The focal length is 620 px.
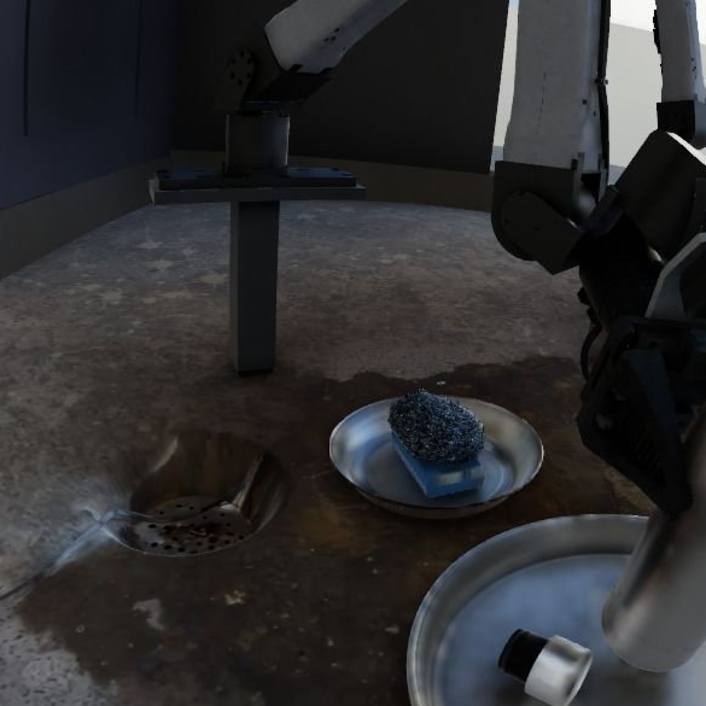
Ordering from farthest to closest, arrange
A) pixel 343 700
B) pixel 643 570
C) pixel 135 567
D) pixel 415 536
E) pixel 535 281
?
pixel 535 281 > pixel 415 536 > pixel 135 567 > pixel 343 700 > pixel 643 570

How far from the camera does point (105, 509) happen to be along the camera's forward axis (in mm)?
487

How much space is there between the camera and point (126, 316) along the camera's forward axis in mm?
790

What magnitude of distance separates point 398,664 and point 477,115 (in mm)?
1269

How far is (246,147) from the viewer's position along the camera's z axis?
0.556 metres

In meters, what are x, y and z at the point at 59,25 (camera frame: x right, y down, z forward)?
(-0.516, -0.562, 0.882)

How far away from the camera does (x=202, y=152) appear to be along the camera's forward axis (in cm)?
145.3

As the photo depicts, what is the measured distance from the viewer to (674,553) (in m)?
0.252

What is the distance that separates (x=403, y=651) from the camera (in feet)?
1.118

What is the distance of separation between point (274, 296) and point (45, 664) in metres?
0.424

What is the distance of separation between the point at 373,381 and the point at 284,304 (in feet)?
0.784

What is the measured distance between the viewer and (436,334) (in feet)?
2.509

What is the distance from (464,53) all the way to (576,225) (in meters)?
1.105

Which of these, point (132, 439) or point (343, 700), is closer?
point (343, 700)

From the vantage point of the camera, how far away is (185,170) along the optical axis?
0.590 metres

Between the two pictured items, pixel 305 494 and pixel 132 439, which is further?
pixel 132 439

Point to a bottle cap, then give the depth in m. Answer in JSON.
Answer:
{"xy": [537, 655], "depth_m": 0.290}

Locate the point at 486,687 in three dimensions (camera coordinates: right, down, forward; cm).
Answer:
(7.4, 19.1, 31.0)
